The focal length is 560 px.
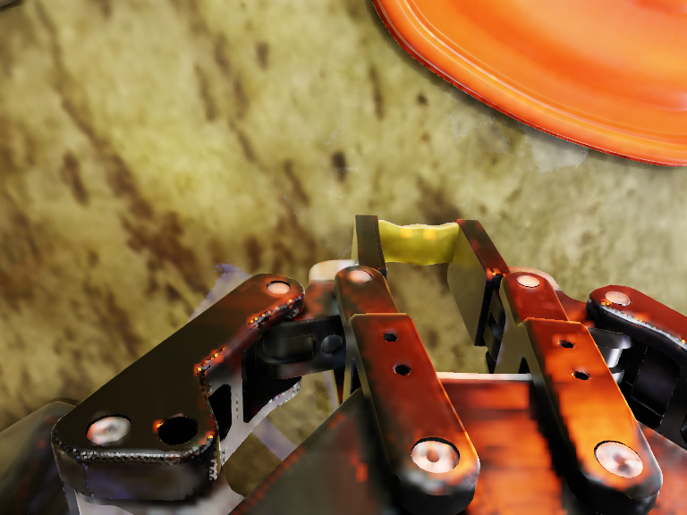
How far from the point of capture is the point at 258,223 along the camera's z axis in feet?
0.64

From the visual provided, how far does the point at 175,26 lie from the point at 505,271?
0.12 meters

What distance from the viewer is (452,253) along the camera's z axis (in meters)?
0.17

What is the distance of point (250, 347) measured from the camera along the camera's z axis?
5.06 inches

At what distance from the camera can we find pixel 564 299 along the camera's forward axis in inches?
5.26

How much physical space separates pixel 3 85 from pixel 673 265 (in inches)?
9.26

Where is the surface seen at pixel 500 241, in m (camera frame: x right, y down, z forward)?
(0.055, -0.005, 0.195)

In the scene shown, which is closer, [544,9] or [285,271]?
[544,9]

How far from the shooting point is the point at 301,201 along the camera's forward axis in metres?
0.19

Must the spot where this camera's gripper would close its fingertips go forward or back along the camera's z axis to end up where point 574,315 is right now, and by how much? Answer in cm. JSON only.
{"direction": "back", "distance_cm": 4.6}

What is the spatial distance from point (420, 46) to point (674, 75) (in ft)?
0.26

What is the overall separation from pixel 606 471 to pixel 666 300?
0.503ft

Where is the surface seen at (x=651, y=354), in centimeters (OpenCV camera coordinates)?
(6.8, 2.1, 12.2)

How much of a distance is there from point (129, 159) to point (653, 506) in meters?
0.17

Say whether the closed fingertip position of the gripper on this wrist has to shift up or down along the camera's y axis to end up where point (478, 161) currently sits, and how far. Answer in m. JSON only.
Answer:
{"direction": "up", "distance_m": 0.029}

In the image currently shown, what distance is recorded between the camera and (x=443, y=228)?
166 mm

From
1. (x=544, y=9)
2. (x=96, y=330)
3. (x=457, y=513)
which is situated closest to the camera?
(x=457, y=513)

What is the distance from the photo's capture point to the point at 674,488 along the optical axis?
0.08m

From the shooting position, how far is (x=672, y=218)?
191 mm

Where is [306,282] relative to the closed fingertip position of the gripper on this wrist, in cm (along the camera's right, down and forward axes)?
(-3.5, 1.3, 3.0)

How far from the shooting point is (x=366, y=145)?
184mm

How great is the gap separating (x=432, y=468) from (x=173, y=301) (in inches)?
6.10

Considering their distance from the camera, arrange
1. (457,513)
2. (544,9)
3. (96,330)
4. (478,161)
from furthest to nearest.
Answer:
(96,330), (478,161), (544,9), (457,513)

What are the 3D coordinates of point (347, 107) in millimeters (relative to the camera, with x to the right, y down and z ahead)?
(1, -48, 180)

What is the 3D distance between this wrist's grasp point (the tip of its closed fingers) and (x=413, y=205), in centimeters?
2.4

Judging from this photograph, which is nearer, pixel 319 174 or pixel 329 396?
pixel 319 174

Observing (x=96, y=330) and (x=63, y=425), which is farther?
(x=96, y=330)
